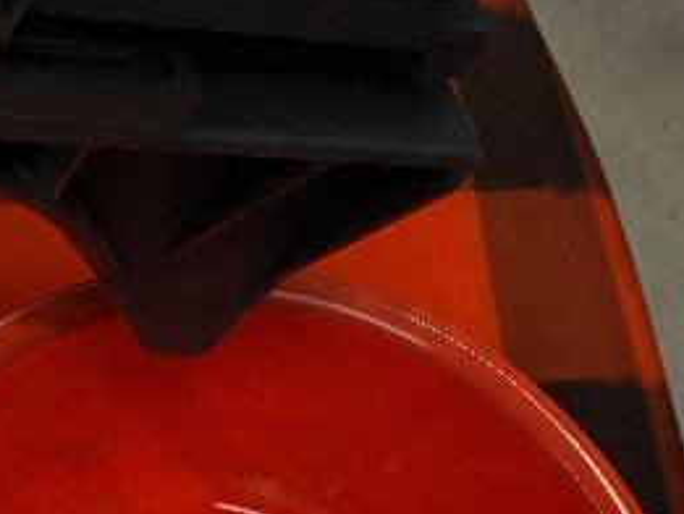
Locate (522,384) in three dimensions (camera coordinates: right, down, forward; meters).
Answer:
(0.032, 0.022, 0.459)

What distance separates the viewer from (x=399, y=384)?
467 mm

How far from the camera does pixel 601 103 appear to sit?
1.429 meters

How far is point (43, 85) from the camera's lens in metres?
0.329

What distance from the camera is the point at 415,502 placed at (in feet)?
1.588

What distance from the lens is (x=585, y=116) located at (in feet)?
4.668

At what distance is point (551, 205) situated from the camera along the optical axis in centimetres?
53.8

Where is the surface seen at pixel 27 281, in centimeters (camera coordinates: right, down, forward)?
(-6.0, 0.5, 49.3)

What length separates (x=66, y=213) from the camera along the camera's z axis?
365mm

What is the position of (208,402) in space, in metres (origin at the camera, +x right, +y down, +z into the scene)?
(-0.024, 0.027, 0.474)

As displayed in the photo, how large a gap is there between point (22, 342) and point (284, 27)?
10.6 centimetres

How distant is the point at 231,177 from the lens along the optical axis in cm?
38.5

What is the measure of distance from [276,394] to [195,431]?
1.7 centimetres

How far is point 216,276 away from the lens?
41.3 centimetres
